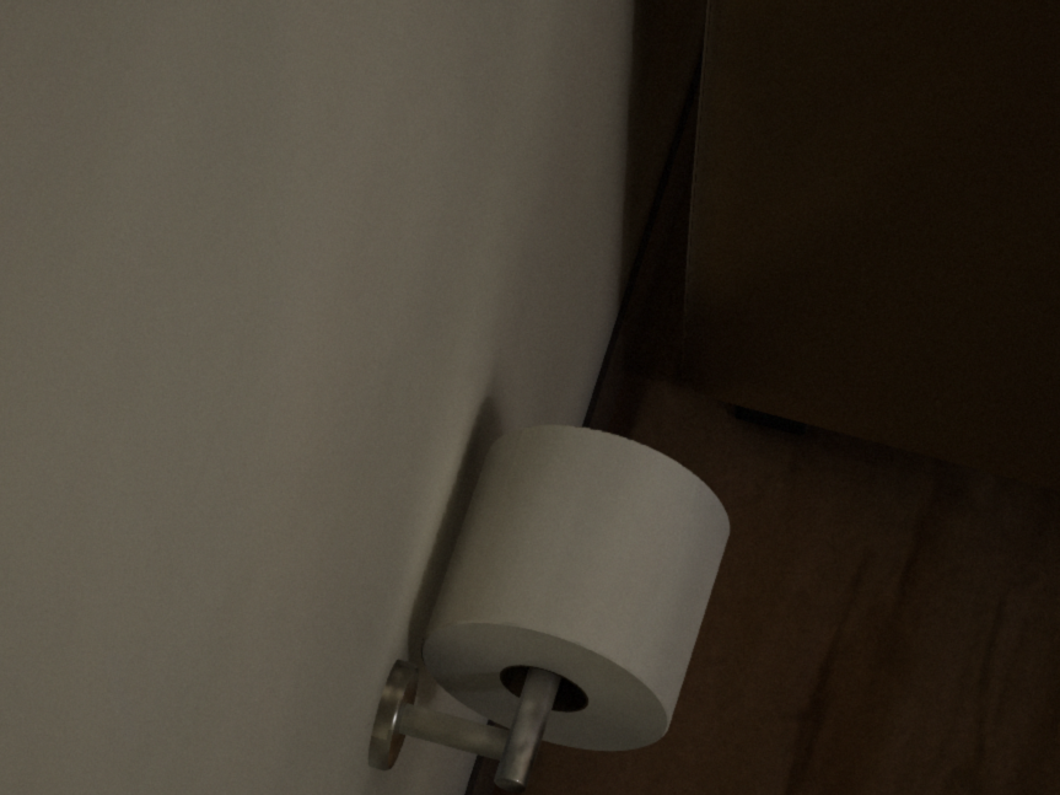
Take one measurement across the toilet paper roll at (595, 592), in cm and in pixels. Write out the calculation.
Real span ≈ 11.6 cm
Endpoints: (455, 546), (699, 627)
Apparent span = √((699 − 455)² + (627 − 546)²) = 257 px
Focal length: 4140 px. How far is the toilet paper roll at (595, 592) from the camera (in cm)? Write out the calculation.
Distance from the camera = focal length × real span ÷ apparent span = 4140 × 11.6 ÷ 257 = 186.9 cm
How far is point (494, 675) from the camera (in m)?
1.87
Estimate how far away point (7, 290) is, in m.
1.01
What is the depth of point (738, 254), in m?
2.21
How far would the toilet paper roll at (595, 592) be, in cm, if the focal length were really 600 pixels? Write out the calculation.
Distance from the camera = focal length × real span ÷ apparent span = 600 × 11.6 ÷ 257 = 27.1 cm
